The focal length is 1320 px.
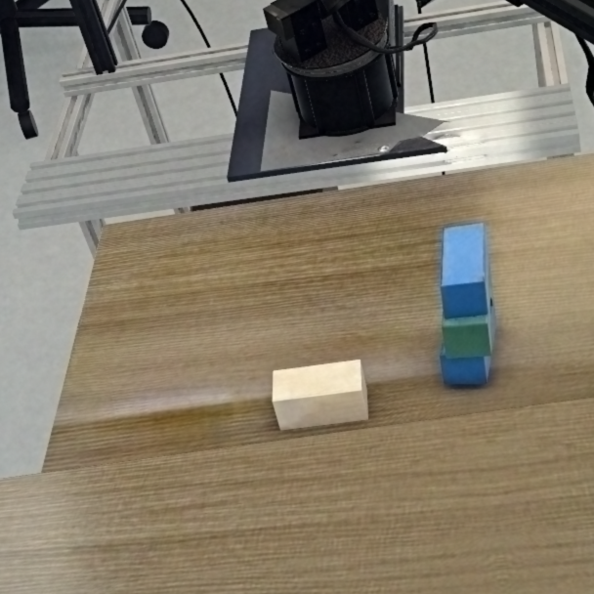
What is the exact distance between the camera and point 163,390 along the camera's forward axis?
37.68 inches

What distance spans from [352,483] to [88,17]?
2.504 ft

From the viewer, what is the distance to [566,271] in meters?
0.96

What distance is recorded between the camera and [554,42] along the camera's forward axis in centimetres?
124.0

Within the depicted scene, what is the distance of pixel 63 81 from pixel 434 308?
0.56 m

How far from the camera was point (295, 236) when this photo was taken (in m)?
1.06

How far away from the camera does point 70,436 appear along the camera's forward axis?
0.94 meters

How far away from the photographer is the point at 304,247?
104.7 cm

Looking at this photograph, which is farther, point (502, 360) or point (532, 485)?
point (502, 360)

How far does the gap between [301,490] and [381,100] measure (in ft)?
1.78

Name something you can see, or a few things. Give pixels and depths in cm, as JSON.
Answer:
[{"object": "blue rectangular block", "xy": [455, 264], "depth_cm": 85.4}, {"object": "green block", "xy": [462, 341], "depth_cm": 86.4}, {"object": "natural wood rectangular block", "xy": [310, 387], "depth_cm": 88.5}]

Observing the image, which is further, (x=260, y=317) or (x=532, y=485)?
(x=260, y=317)

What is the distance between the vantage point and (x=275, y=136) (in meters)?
1.17

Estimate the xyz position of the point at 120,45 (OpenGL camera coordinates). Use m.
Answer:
(-0.207, 0.296, -1.555)

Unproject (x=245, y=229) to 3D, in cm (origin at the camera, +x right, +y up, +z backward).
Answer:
(-4.2, 5.6, -108.2)

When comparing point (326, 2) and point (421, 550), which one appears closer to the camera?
point (421, 550)

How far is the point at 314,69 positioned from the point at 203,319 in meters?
0.24

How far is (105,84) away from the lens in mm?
1350
